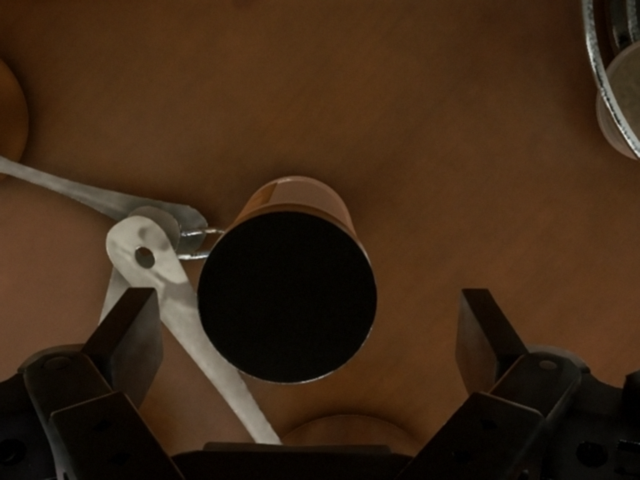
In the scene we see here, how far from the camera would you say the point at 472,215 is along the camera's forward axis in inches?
9.40

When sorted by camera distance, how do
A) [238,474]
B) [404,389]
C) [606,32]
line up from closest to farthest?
[238,474]
[606,32]
[404,389]

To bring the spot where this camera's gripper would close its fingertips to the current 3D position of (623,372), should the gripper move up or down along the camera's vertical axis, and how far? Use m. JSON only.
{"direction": "down", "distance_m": 0.036}

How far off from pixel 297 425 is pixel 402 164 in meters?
0.116

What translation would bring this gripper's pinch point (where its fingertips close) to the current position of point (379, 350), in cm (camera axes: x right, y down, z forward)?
(2.7, 2.6, 7.9)

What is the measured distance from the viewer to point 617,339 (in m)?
0.250

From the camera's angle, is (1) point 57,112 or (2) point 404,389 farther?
(2) point 404,389

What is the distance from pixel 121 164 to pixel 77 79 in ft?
0.112

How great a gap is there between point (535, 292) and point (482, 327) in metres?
0.121

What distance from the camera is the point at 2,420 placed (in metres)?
0.109

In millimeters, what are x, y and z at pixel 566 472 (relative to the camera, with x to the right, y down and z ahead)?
(46, 43, 113)

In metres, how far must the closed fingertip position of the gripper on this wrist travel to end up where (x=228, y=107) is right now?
0.095

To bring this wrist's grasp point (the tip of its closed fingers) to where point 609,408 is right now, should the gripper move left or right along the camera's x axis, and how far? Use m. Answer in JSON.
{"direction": "right", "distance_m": 0.055}

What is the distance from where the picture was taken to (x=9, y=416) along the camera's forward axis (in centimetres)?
11.0

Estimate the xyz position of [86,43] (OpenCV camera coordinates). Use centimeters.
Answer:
(-8.5, -7.1, 22.4)

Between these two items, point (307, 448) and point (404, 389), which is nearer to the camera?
point (307, 448)

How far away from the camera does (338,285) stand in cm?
15.0

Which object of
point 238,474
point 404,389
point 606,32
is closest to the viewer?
point 238,474

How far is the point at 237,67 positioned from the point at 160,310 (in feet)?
0.304

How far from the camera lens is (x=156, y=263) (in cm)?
19.8

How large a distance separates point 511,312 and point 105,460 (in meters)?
0.195

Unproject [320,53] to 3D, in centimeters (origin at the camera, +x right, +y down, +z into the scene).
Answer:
(0.0, -6.8, 22.5)

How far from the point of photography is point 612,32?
8.69 inches

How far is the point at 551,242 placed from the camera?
0.241m

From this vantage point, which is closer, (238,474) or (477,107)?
(238,474)

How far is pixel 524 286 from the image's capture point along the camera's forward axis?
0.245 m

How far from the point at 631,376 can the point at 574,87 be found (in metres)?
0.149
